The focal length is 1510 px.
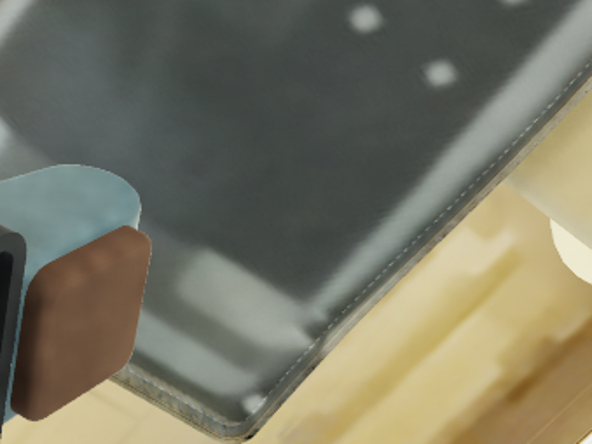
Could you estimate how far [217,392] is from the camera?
23.5cm

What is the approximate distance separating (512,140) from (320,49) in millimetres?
31

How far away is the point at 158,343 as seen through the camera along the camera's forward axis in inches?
9.03

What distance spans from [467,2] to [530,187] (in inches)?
1.28

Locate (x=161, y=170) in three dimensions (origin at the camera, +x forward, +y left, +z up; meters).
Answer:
(0.215, 0.019, 0.007)

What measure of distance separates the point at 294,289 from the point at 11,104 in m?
0.050

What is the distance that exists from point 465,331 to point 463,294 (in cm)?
3.3

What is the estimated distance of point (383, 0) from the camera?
0.204 m

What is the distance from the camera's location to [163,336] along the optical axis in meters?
0.229

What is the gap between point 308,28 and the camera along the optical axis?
0.206 metres

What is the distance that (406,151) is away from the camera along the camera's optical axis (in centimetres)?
21.6

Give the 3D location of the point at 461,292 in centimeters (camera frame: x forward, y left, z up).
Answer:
(112.7, -12.4, -5.3)

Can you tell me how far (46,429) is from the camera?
116.5cm

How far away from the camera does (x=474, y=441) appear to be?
47.15 inches

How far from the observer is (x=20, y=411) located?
0.530 feet

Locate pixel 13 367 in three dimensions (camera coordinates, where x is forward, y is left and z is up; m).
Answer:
(0.159, 0.030, -0.015)
